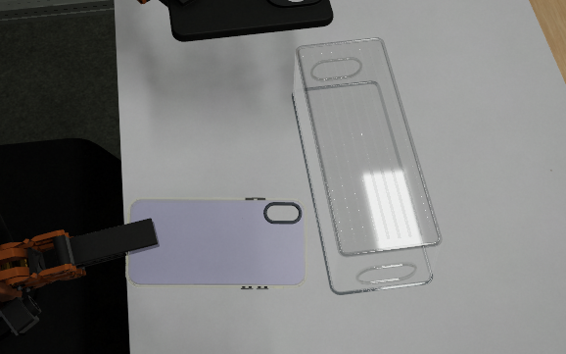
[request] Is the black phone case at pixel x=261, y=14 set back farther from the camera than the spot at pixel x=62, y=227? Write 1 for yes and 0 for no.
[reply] 0
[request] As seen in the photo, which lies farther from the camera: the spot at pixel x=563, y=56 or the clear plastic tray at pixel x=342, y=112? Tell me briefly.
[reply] The spot at pixel x=563, y=56 is further.
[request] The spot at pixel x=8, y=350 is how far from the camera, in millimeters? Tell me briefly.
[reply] Estimated at 1070 mm.
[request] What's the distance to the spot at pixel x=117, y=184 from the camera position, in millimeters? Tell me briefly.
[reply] I'd estimate 1214 mm.
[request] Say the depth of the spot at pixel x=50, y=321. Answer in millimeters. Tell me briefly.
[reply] Estimated at 1093 mm.
